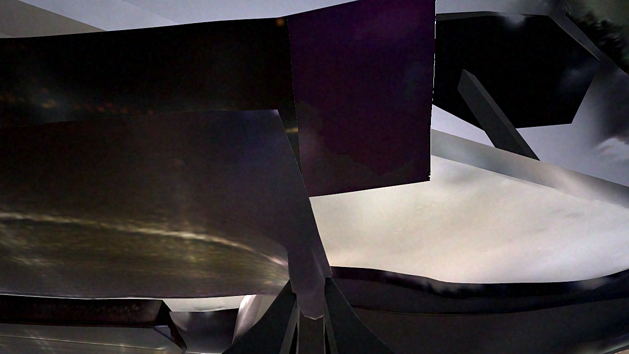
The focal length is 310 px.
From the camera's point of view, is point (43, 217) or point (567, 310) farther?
point (567, 310)

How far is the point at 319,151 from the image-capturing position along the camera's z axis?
144 millimetres

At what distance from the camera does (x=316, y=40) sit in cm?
10.7

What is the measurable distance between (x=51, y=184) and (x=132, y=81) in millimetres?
45

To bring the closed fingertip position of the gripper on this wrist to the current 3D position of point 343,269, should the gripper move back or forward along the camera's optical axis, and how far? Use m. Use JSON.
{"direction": "forward", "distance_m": 0.117}

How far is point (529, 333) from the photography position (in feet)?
0.870

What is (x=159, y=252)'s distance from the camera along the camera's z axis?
0.123m

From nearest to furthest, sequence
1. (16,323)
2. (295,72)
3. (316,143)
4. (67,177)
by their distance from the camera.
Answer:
(67,177) < (295,72) < (316,143) < (16,323)

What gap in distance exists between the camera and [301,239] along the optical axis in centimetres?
9.5

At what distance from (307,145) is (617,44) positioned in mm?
1105

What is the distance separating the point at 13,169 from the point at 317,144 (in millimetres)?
104

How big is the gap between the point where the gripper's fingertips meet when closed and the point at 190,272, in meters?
0.059

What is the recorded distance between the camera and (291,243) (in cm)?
9.6

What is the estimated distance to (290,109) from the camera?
0.125m

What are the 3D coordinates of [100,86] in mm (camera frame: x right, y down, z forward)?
(-82, -35, 117)

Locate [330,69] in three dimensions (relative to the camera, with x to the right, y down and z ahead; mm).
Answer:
(6, -41, 115)

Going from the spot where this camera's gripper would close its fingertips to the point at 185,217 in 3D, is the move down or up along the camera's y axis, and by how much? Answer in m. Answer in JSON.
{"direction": "up", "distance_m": 0.028}

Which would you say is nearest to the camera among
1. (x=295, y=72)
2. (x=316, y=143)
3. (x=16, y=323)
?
(x=295, y=72)

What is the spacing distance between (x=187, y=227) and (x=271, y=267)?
0.116 feet

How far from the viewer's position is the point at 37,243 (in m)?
0.116

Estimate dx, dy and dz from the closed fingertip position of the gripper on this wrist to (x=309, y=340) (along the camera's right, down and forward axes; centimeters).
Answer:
(-0.3, 8.9, 13.3)

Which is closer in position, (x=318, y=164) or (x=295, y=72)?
(x=295, y=72)

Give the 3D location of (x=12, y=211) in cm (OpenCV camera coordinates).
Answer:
(-10.1, 1.1, 10.2)

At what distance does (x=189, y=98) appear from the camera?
0.121 m

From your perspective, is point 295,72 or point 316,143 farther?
point 316,143

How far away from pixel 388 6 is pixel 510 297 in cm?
25.2
